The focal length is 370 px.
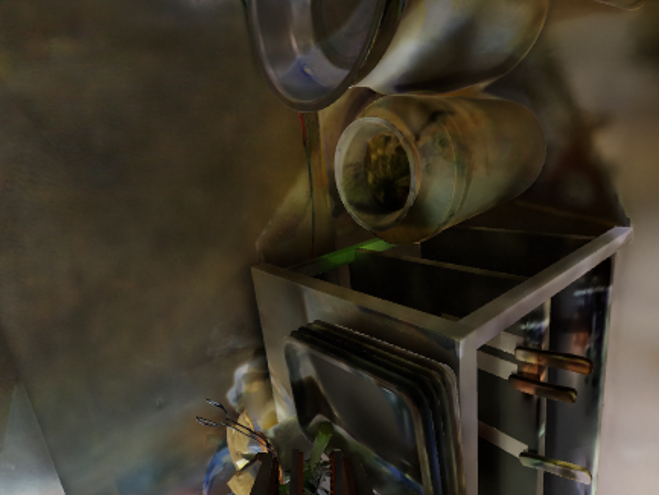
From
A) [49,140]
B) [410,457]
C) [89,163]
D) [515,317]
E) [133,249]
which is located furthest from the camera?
[133,249]

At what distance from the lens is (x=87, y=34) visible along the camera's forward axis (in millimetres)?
733

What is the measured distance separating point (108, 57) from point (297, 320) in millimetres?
693

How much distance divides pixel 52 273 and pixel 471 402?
0.828 m

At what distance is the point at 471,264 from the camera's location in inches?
48.56

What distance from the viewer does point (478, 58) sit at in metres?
0.953

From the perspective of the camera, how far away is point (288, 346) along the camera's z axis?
0.680 m

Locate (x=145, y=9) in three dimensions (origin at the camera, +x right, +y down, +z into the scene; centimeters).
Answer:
(-40.3, -51.4, 79.3)

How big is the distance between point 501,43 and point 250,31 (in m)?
0.617

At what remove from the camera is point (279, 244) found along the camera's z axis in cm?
107.9

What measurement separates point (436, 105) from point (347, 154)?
0.239m

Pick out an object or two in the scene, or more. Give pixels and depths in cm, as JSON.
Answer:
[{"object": "metal tray", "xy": [417, 390], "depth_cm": 46.2}]

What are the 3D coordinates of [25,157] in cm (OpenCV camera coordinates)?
(-59.7, -17.5, 69.3)

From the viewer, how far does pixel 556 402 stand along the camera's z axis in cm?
113.2

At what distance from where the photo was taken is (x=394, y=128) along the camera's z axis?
807 millimetres

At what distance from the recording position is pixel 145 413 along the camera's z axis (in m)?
0.903

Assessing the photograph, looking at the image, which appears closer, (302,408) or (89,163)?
(302,408)

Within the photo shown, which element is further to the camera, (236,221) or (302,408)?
(236,221)
